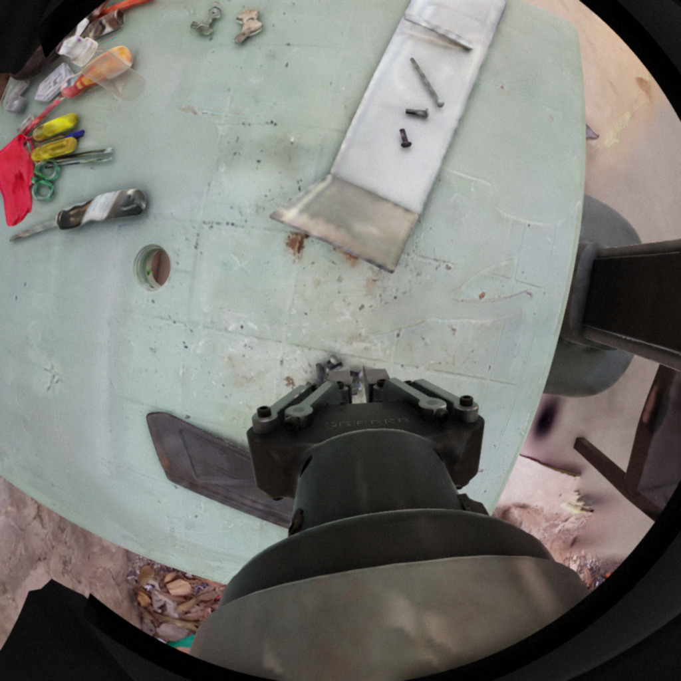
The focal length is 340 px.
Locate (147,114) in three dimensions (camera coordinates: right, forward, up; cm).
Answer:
(-19.7, 24.9, 23.1)

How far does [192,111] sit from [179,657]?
0.363 metres

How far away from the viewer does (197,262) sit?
28.0 cm

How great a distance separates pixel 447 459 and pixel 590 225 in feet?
2.827

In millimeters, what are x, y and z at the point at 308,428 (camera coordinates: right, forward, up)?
(-12, 124, -33)

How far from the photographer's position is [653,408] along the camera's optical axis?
25.00 inches

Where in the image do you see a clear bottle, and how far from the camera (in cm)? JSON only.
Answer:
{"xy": [99, 69], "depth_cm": 17.3}

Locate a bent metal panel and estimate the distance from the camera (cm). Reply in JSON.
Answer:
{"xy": [349, 215], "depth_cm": 22.8}

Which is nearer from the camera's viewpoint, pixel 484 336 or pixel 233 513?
pixel 484 336

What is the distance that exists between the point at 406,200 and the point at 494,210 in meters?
0.083

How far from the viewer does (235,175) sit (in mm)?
264

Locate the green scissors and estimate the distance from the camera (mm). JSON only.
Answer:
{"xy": [56, 173], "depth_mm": 253}

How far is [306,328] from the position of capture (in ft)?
0.949

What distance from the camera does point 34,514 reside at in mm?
464

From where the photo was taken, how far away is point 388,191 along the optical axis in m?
0.258

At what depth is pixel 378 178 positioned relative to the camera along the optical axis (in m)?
0.256

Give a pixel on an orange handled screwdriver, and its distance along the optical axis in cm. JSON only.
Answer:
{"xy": [72, 88], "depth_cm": 21.7}

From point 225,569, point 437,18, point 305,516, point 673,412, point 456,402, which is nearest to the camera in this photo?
point 305,516

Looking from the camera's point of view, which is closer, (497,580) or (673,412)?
(497,580)

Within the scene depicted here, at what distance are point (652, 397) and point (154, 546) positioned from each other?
3.879 feet

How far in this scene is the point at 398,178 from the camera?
25.5 centimetres
